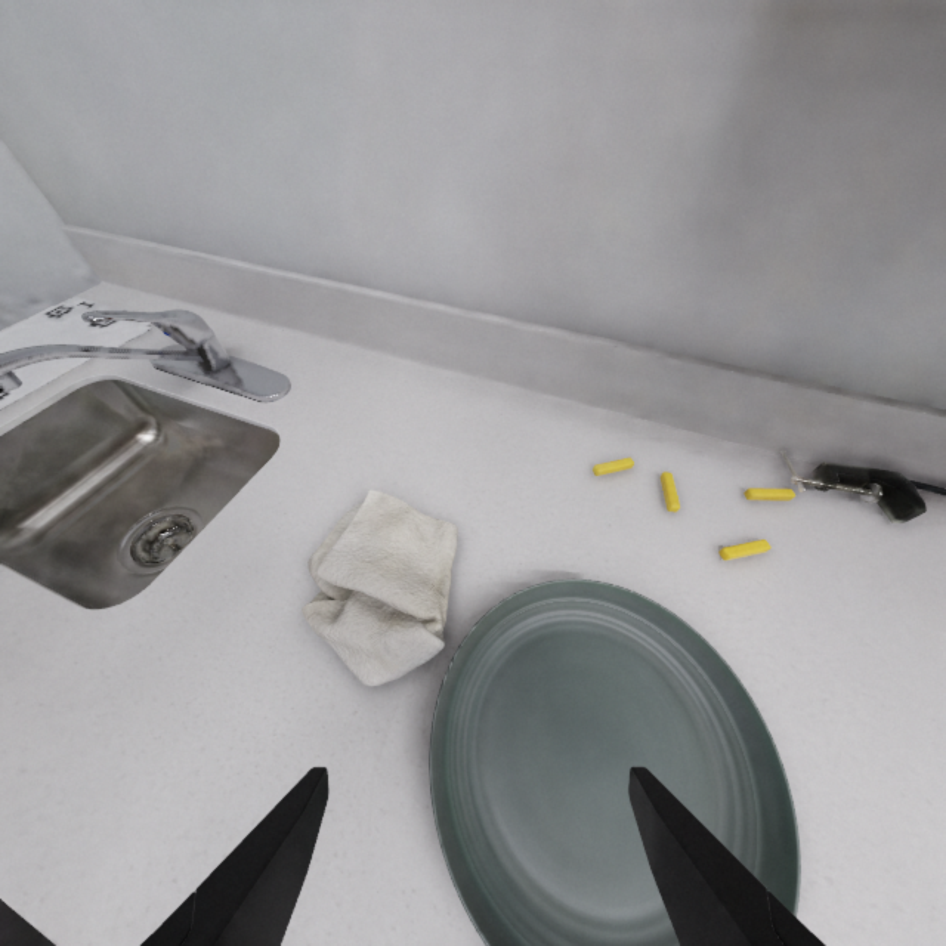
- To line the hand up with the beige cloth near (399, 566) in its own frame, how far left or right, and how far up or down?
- left: 7.1 centimeters and down: 3.5 centimeters
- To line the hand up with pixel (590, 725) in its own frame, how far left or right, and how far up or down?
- right: 9.3 centimeters and down: 14.0 centimeters
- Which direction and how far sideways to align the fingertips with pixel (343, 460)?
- left: 16.8 centimeters
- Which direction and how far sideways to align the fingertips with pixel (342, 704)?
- left: 11.2 centimeters
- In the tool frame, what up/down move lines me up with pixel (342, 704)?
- down: 13.3 centimeters
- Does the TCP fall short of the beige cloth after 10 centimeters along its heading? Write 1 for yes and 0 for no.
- 1
